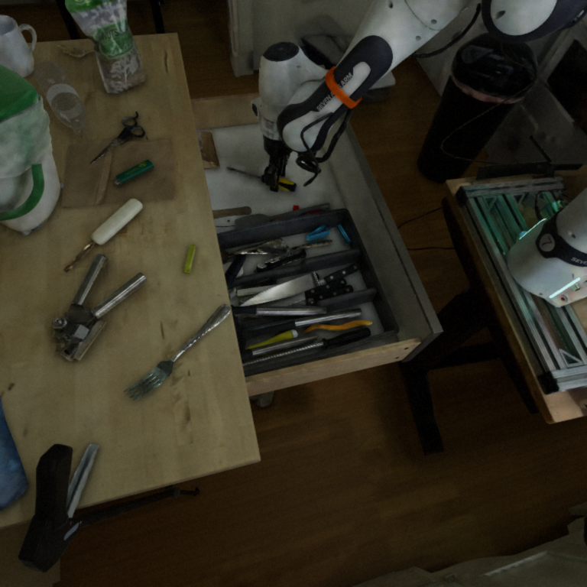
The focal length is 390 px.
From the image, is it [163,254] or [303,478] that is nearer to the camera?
[163,254]

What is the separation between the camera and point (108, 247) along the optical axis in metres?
0.720

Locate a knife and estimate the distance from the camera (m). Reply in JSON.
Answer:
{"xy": [302, 282], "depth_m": 0.907}

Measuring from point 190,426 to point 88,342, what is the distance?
209mm

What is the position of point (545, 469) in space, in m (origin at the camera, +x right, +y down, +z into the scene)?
(0.935, 0.654, 1.461)

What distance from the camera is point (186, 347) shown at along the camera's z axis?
636 millimetres

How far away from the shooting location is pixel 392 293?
875mm

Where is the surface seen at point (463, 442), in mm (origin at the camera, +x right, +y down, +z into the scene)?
(641, 561, 1484)

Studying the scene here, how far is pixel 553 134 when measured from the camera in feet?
5.608

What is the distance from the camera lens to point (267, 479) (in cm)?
137.5

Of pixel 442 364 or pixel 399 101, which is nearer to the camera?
pixel 442 364

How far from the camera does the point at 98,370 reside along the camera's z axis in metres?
0.619

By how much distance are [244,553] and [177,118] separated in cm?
129.6

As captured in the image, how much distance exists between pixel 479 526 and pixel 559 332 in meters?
0.902

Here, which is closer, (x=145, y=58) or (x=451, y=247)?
(x=145, y=58)

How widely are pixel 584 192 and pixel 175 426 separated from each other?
0.783 meters

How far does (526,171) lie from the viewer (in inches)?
39.29

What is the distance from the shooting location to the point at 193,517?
1306mm

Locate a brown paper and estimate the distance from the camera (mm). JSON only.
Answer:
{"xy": [98, 180], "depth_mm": 784}
